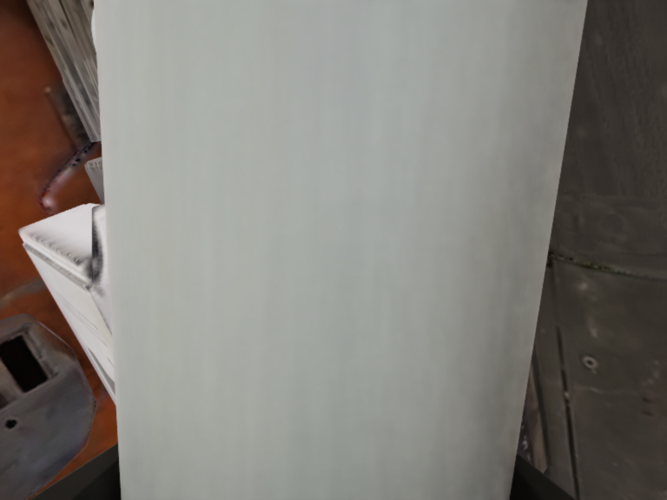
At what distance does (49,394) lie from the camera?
0.233m

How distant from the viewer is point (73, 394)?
24.0cm

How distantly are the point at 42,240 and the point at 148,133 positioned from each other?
15.2cm

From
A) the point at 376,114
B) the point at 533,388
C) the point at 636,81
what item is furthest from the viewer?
the point at 533,388

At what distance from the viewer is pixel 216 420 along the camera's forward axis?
5.6cm

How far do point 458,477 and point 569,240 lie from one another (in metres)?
0.184

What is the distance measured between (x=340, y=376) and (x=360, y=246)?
15 millimetres

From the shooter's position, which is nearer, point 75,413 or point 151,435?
point 151,435

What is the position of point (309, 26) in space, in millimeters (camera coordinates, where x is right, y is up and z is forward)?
(-2, 21, 45)

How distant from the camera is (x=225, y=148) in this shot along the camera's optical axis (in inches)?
1.92

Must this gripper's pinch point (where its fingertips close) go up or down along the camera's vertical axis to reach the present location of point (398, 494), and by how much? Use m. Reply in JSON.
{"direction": "up", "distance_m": 0.017}

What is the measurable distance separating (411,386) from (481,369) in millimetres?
10

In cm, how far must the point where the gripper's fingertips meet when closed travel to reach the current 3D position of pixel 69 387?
18.8

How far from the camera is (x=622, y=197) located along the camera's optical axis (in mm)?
192

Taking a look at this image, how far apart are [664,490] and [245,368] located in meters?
0.282

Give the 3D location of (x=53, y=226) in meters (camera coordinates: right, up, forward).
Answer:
(-0.118, 0.010, 0.198)

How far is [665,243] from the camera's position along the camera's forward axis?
188mm

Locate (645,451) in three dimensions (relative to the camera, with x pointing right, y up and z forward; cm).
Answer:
(15.8, -10.2, 23.8)

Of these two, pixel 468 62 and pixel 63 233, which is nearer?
pixel 468 62

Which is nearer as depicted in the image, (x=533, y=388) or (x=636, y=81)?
(x=636, y=81)

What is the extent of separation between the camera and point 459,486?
62 mm

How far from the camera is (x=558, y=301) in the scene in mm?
235

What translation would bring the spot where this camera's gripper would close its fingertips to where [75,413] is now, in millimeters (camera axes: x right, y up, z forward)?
(-130, -37, 136)

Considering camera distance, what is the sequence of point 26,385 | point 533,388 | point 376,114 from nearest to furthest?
point 376,114
point 26,385
point 533,388

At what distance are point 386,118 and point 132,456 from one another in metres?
0.059

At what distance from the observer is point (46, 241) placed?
0.172 meters

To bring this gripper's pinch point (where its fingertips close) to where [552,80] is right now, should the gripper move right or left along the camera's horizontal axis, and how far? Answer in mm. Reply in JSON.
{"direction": "right", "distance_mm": 29}
